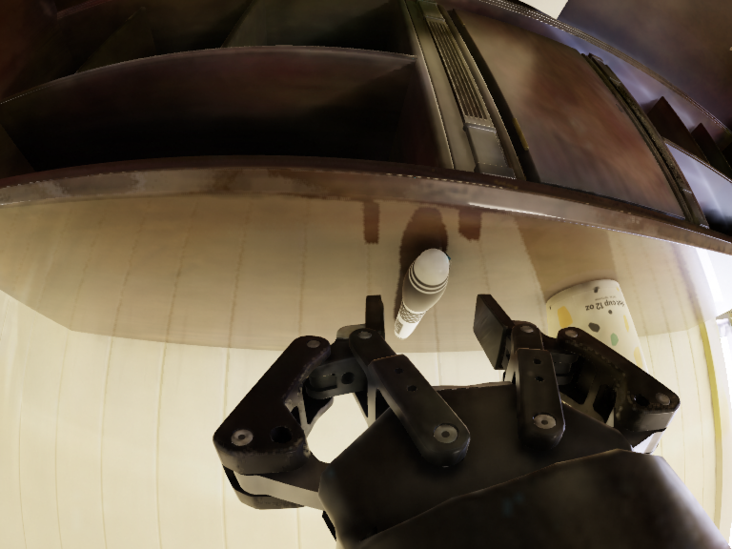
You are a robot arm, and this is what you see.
<question>From the camera's point of view, is the point at (21, 250) or the point at (156, 433) farther away?</question>
<answer>The point at (156, 433) is the more distant one.</answer>
<question>Estimate how far from the lens the point at (192, 479) is. (Unit: cm)</question>
<answer>It's roughly 29.7 cm from the lens.</answer>
<question>Is the point at (296, 149) farther from the camera than the point at (370, 293), or is it the other way around?</question>
<answer>The point at (296, 149), I'd say.</answer>
